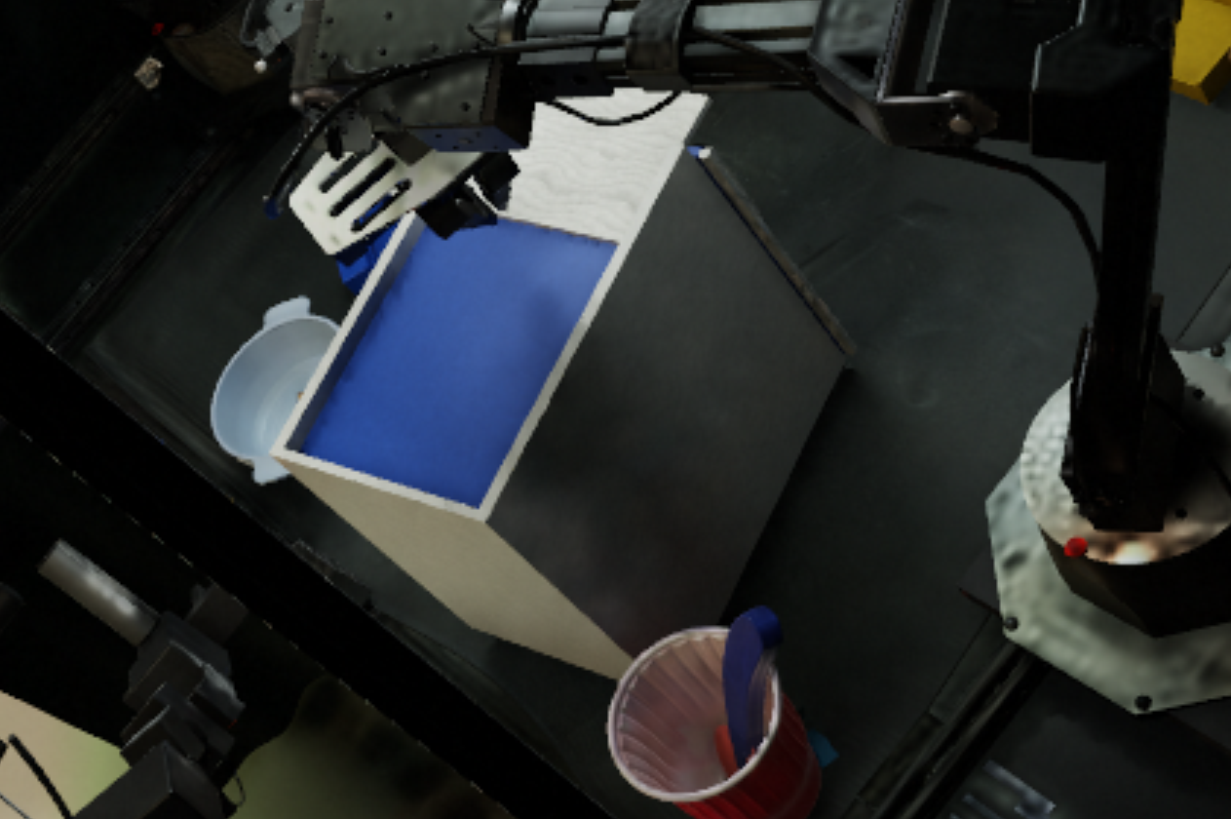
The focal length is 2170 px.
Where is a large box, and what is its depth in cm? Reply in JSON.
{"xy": [562, 513], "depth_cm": 117.0}
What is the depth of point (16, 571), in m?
2.147
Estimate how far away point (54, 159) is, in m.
1.939
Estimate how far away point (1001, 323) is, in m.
1.319
